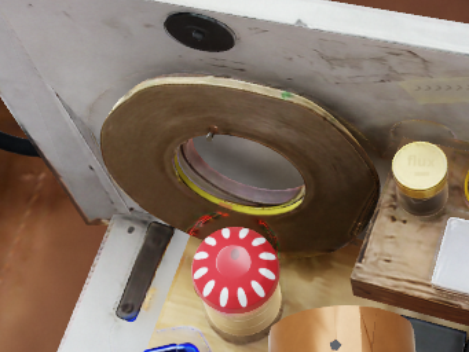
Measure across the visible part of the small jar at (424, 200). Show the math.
Actual span ≈ 2.4 cm
Edge pixels: (399, 202), (446, 199)
Apparent span = sqrt((446 - 399)^2 + (202 - 199)^2) = 47 px
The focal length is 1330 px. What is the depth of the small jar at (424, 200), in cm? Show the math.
Depth = focal length * actual span / apparent span = 1330 * 2.4 / 47 = 67.9 cm
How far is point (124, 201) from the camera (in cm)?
95.5
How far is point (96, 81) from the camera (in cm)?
81.0
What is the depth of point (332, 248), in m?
0.803
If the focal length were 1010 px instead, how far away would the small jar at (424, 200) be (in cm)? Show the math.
Depth = focal length * actual span / apparent span = 1010 * 2.4 / 47 = 51.6 cm
